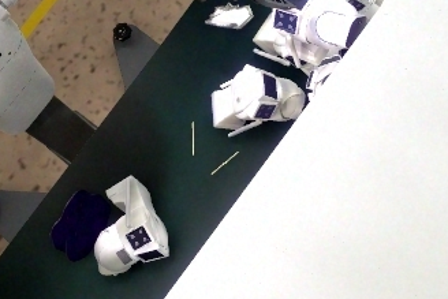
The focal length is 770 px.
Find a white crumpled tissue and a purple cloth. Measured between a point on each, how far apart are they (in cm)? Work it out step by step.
White crumpled tissue: at (231, 21), depth ~ 176.0 cm
Purple cloth: at (75, 216), depth ~ 166.5 cm
Gap across the image ~ 55.0 cm
Depth gap = 176.0 - 166.5 = 9.5 cm
Distance = sqrt(gap across the image**2 + depth gap**2) = sqrt(55.0**2 + 9.5**2) = 55.8 cm
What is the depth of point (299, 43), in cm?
142.0
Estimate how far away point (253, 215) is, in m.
1.027
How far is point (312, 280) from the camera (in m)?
0.974
